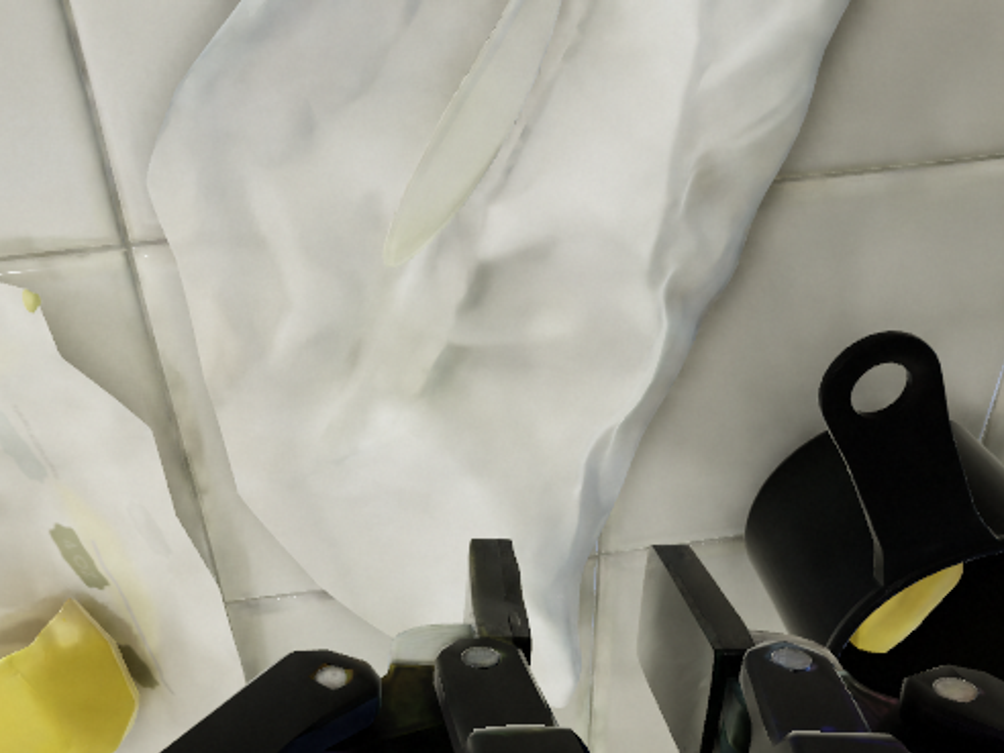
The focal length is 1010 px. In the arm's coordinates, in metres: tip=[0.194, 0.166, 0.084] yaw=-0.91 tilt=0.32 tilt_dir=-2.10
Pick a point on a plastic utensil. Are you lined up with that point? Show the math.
Plastic utensil: pixel (509, 45)
Spot straight below the gripper: (488, 350)
Offset right in the picture ≈ 0.000 m
Offset up in the picture ≈ 0.066 m
Picture right, in the arm's axes = (cos(yaw), sin(yaw)) = (cos(-0.91), sin(-0.91)) = (0.614, -0.790)
Picture up, in the arm's axes = (-sin(yaw), cos(yaw)) = (0.790, 0.614)
Move = offset right × picture right + offset up × picture up = 0.000 × (0.614, -0.790) + 0.066 × (0.790, 0.614) = (0.052, 0.041) m
New position = tip + move = (0.194, 0.166) + (0.052, 0.041) = (0.246, 0.207) m
Distance to move = √(0.052² + 0.041²) = 0.066 m
Lined up (within 0.02 m)? 0.066 ≥ 0.02, so no
